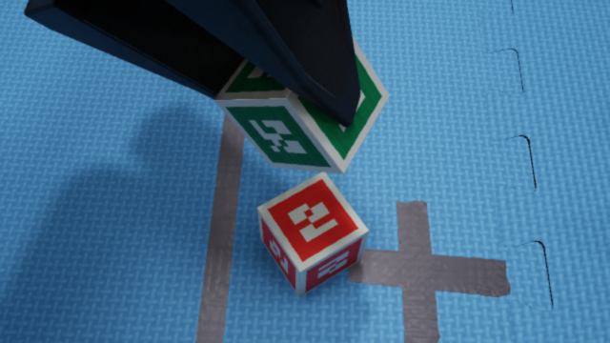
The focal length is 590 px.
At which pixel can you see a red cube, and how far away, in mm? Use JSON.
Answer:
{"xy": [333, 230], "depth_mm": 236}

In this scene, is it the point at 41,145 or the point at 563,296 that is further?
the point at 41,145

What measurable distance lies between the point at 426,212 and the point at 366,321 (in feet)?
0.195

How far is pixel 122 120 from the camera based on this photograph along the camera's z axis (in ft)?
0.981

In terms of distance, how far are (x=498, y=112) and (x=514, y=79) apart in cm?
2.5

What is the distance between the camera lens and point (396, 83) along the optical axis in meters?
0.314

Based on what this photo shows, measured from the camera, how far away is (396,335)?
0.248 metres

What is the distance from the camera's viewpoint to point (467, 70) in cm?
31.9

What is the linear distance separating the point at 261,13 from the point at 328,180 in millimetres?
128

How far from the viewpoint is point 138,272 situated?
0.851 feet

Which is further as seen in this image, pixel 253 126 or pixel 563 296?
pixel 563 296

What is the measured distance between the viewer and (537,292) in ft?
0.847

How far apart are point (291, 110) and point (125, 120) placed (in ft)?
0.528

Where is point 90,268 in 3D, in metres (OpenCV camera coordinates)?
(-0.094, 0.042, 0.260)

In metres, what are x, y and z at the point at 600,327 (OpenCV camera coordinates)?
(0.125, 0.066, 0.251)

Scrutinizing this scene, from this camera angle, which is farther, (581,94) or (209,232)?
(581,94)

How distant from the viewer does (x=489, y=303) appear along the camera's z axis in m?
0.256

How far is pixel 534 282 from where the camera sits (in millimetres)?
261
